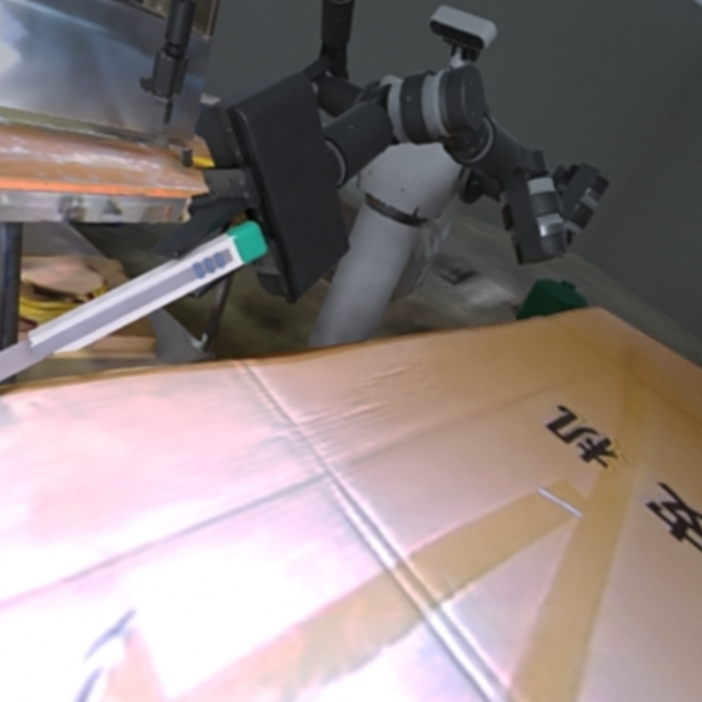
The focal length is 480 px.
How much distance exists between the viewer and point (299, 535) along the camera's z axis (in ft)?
0.847

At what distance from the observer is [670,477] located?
0.464m

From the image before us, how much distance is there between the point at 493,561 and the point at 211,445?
0.183 meters

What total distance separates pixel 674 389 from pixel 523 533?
524 millimetres

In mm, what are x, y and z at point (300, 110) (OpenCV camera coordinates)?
(-34, -167, 322)

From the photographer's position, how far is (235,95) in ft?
1.002

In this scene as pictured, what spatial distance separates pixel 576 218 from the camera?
0.996m

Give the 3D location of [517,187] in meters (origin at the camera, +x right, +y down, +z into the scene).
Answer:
(0.241, -0.238, 0.670)

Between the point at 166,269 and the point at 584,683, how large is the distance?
1.028 ft

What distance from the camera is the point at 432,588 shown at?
26.2cm

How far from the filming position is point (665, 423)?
0.573 m

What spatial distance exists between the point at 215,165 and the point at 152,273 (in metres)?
0.098

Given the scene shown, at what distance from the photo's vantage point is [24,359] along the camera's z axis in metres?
0.254

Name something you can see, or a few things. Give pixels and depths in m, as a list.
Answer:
- utility knife (163, 291): 0.276 m

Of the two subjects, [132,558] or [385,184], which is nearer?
[132,558]

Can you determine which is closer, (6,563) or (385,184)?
(6,563)

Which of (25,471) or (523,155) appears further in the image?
(523,155)

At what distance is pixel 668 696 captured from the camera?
0.856ft
